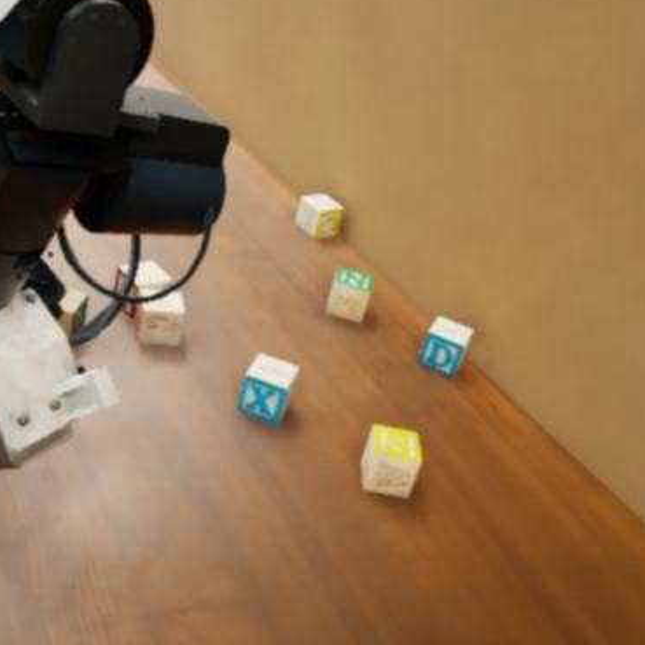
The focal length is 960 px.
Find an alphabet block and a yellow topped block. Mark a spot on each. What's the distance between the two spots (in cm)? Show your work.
Alphabet block: pixel (273, 392), depth ≈ 62.9 cm
Yellow topped block: pixel (388, 474), depth ≈ 59.5 cm
Difference across the image ≈ 8.6 cm
Depth difference = 62.9 - 59.5 = 3.4 cm
Distance = sqrt(difference across the image^2 + depth difference^2) = sqrt(8.6^2 + 3.4^2) = 9.2 cm
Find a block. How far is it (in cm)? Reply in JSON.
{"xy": [359, 287], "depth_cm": 76.7}
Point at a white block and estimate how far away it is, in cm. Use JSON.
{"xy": [325, 214], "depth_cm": 88.3}
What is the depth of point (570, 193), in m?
0.68
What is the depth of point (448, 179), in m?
0.78
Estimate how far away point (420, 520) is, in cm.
59.0
